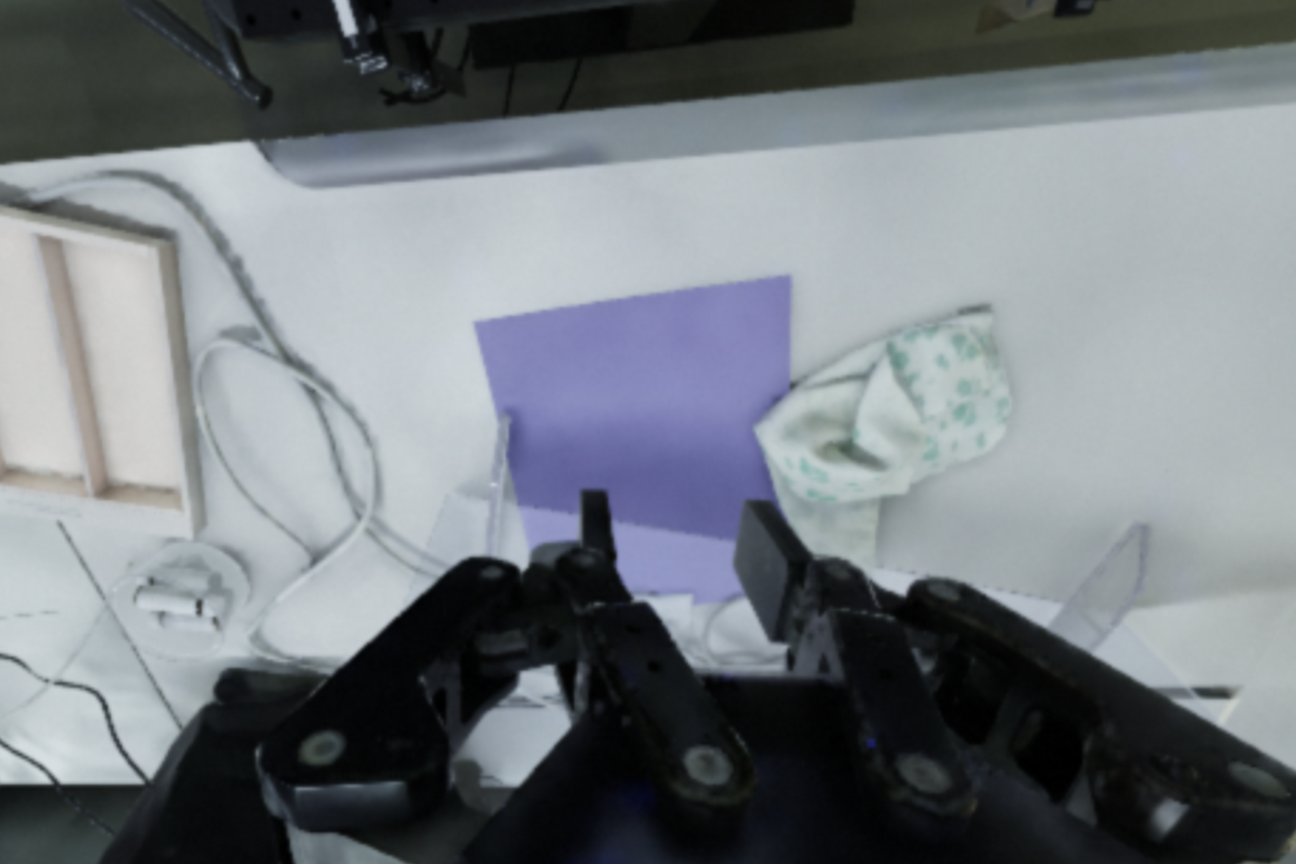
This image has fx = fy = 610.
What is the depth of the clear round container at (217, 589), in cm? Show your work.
Real size: about 13.4 cm
Opposite edges: (135, 647), (227, 555)
Size in pixels = sqrt((227 - 135)^2 + (647 - 555)^2) = 130 px
Distance from the camera = focal length * real size / size in pixels = 610 * 13.4 / 130 = 62.9 cm
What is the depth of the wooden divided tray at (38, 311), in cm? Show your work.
Real size: about 28.1 cm
Opposite edges: (32, 213), (67, 522)
Size in pixels = sqrt((67 - 32)^2 + (522 - 213)^2) = 311 px
Distance from the camera = focal length * real size / size in pixels = 610 * 28.1 / 311 = 55.1 cm
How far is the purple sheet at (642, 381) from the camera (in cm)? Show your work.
Real size: about 22.4 cm
Opposite edges: (631, 295), (663, 528)
Size in pixels = sqrt((663 - 631)^2 + (528 - 295)^2) = 235 px
Distance from the camera = focal length * real size / size in pixels = 610 * 22.4 / 235 = 58.1 cm
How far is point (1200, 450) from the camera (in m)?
0.544
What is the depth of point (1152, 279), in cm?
47.5
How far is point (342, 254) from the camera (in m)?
0.496
